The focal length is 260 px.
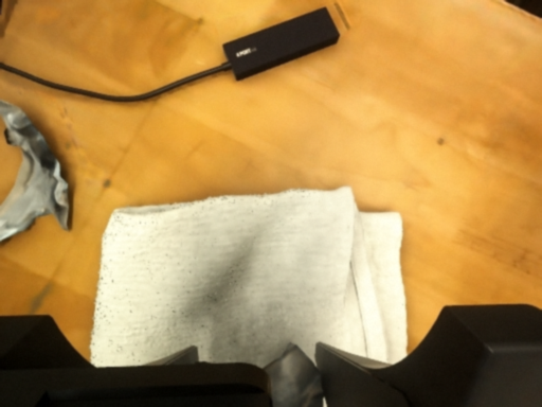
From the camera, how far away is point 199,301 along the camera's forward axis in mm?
173

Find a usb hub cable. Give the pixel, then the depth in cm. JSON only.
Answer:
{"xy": [223, 66], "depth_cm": 20.5}

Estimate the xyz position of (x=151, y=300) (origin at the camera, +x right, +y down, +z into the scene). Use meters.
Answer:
(-0.078, 0.063, 0.171)

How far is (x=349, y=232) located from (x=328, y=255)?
0.02m

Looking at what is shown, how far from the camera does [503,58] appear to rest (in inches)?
9.07

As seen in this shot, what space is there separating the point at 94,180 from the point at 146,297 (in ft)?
0.32

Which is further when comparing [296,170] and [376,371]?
[296,170]

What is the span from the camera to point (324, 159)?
0.21 m

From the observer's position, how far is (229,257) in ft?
0.57

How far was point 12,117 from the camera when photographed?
0.611 ft

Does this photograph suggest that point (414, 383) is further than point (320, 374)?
No

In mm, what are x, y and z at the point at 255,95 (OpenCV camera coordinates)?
(-13, -88, 214)

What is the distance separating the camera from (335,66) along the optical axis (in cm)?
22.1

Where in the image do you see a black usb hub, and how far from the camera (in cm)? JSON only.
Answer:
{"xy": [317, 28], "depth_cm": 21.2}

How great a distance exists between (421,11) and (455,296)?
0.24 m

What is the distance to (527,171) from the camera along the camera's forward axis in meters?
0.22

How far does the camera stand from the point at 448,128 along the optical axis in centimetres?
22.0

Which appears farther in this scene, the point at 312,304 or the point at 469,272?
the point at 469,272

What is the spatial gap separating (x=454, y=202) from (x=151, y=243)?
23.3cm
